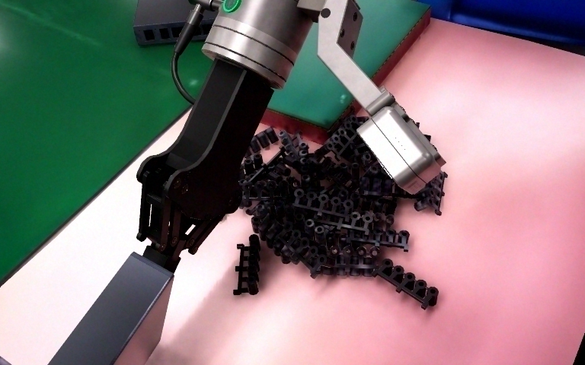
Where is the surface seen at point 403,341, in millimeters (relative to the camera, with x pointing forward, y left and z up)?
(455, -78, -112)

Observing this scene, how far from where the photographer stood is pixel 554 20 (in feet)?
2.223

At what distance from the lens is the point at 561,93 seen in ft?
2.050

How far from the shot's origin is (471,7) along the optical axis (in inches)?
27.87

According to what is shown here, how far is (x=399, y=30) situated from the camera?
67.8cm

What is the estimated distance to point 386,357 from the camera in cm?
44.8

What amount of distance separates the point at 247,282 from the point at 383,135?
18.6cm

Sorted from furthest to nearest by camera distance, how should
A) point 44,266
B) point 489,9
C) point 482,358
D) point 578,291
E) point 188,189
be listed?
point 489,9 > point 44,266 > point 578,291 > point 482,358 > point 188,189

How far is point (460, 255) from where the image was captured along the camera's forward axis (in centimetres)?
50.2

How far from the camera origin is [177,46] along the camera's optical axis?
16.93 inches

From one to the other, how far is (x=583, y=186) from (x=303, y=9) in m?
0.300

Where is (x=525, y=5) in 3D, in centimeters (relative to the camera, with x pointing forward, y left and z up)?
(68.1, -24.5, 18.6)

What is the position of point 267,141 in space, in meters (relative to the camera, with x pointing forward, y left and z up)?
(0.599, 0.023, 0.038)

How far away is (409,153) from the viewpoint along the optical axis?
34.1 centimetres

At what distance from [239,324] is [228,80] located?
18.4 centimetres

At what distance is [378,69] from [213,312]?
29.6 centimetres

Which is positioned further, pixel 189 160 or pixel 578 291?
pixel 578 291

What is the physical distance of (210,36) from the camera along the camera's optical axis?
0.400m

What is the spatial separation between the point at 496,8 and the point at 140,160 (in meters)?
0.407

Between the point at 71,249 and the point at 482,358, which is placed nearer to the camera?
the point at 482,358

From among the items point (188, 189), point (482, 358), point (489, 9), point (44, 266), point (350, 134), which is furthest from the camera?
point (489, 9)

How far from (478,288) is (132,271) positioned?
0.255 metres

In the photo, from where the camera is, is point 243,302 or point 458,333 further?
point 243,302
